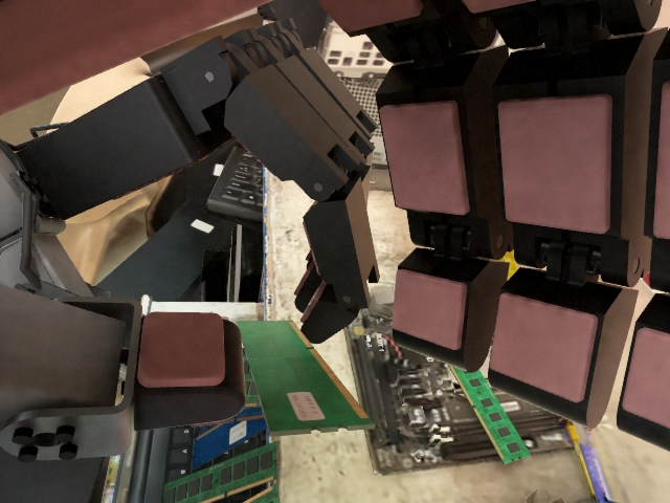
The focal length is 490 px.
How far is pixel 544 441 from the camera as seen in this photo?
0.46m

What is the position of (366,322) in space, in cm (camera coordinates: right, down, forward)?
(3.4, 7.4, 51.8)

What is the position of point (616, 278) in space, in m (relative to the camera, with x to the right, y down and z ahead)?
(0.065, 0.006, 0.114)

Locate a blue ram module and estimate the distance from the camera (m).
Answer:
(214, 446), 0.455 m

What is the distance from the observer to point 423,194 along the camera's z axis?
0.441 ft

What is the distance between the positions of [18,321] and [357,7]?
106 mm

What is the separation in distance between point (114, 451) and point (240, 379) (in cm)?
3.4

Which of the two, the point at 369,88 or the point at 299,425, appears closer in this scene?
the point at 299,425

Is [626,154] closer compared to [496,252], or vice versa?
[626,154]

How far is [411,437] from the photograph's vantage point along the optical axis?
43.9 centimetres

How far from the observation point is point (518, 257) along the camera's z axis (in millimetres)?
132

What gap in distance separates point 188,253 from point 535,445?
0.92 metres

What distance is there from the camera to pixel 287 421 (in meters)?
0.14

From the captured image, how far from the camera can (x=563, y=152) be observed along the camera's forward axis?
0.10 m

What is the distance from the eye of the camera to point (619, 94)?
0.09 meters

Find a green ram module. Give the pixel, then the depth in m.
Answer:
(299,410), 0.148 m

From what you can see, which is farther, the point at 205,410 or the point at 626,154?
the point at 205,410

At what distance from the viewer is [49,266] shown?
0.21m

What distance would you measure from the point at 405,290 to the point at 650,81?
0.08m
